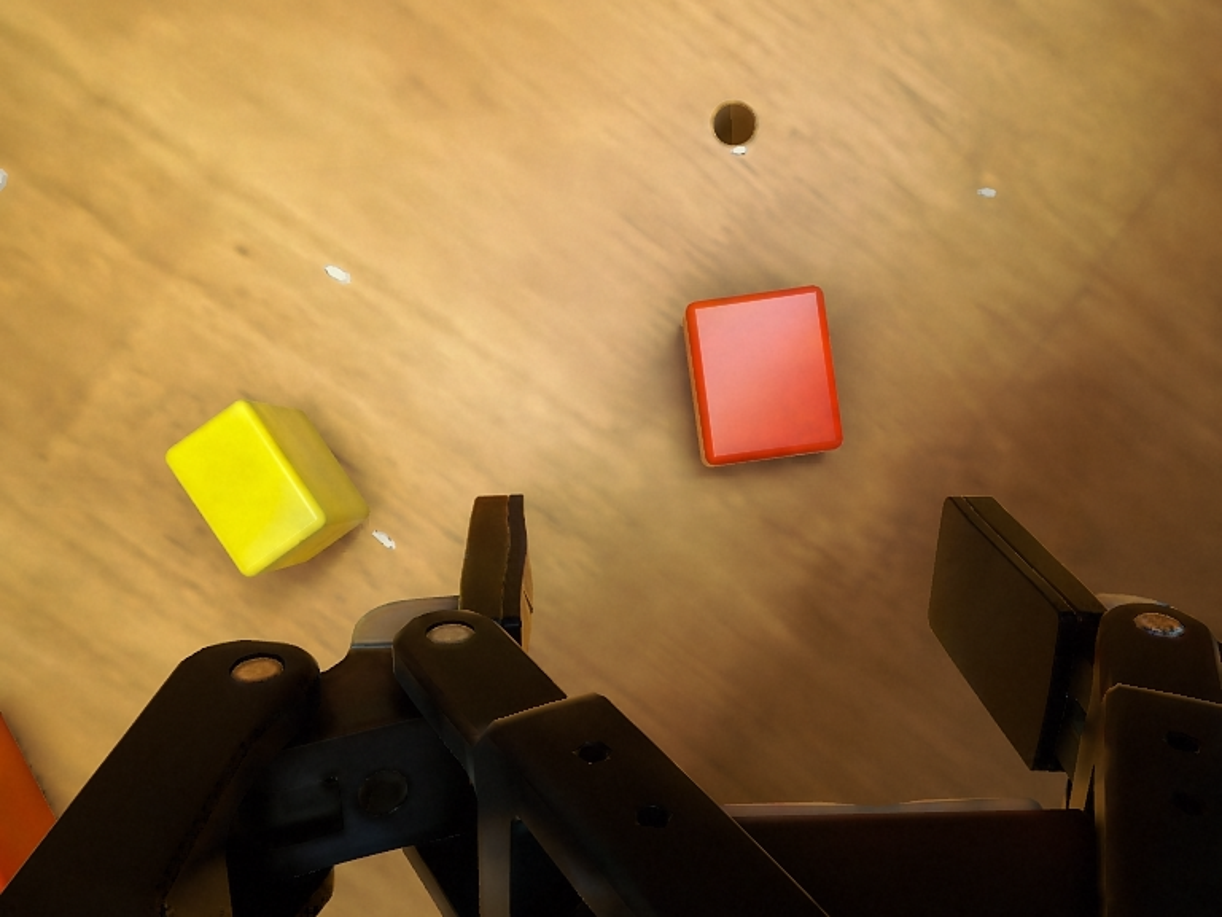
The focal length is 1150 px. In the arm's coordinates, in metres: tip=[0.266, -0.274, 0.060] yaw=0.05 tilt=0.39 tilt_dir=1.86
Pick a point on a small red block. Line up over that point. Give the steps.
Small red block: pixel (756, 390)
Going straight down, the gripper lands at: (696, 522)
Gap right in the picture ~ 0.011 m
Gap up in the picture ~ 0.026 m
Picture right, in the arm's axes = (cos(yaw), sin(yaw)) = (cos(0.05), sin(0.05)) = (0.999, 0.050)
Picture up, in the arm's axes = (-sin(yaw), cos(yaw)) = (-0.050, 0.999)
Move = gap right * picture right + gap up * picture up = 0.011 * (0.999, 0.050) + 0.026 * (-0.050, 0.999) = (0.010, 0.027) m
Goal = tip + move = (0.266, -0.274) + (0.010, 0.027) = (0.276, -0.247) m
Distance to move = sqrt(0.010**2 + 0.027**2) = 0.029 m
Already lined up (within 0.02 m)? 0.029 >= 0.02, so no
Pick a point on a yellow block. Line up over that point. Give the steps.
Yellow block: pixel (239, 452)
Going straight down, the gripper lands at: (696, 522)
Gap right in the picture ~ -0.085 m
Gap up in the picture ~ 0.014 m
Picture right, in the arm's axes = (cos(yaw), sin(yaw)) = (cos(0.05), sin(0.05)) = (0.999, 0.050)
Picture up, in the arm's axes = (-sin(yaw), cos(yaw)) = (-0.050, 0.999)
Move = gap right * picture right + gap up * picture up = -0.085 * (0.999, 0.050) + 0.014 * (-0.050, 0.999) = (-0.086, 0.010) m
Goal = tip + move = (0.266, -0.274) + (-0.086, 0.010) = (0.180, -0.264) m
Distance to move = sqrt((-0.086)**2 + 0.010**2) = 0.087 m
Already lined up (within 0.02 m)? 0.087 >= 0.02, so no
